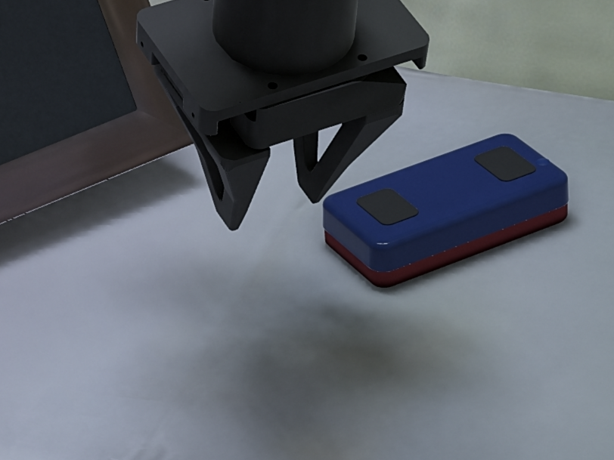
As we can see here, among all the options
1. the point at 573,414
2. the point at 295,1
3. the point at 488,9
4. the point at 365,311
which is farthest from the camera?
the point at 488,9

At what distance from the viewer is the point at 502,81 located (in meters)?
1.353

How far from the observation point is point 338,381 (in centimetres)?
111.5

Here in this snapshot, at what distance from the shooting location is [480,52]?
1.350m

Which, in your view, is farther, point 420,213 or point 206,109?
point 420,213

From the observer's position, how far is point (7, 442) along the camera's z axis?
109.1cm

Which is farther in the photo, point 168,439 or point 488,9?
point 488,9

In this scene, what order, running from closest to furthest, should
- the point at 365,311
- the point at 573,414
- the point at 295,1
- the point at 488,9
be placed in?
the point at 295,1
the point at 573,414
the point at 365,311
the point at 488,9

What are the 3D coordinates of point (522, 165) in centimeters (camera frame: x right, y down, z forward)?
(9.8, -2.9, 120.6)

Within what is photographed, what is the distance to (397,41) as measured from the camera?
3.466ft

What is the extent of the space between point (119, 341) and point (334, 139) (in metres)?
0.136

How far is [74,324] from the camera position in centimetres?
116.0

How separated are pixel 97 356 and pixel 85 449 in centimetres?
6.5

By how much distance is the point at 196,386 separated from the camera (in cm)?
111.7

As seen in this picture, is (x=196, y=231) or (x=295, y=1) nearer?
(x=295, y=1)

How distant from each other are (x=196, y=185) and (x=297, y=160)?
0.423ft

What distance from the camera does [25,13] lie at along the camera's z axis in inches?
47.89

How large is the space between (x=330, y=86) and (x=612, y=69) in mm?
313

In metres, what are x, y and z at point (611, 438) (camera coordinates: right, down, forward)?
(0.123, 0.084, 1.072)

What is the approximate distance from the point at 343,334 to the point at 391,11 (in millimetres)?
153

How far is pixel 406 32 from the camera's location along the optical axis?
106.1 cm

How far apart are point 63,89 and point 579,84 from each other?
0.276m

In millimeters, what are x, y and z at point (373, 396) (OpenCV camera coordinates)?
(28, 69, 1104)
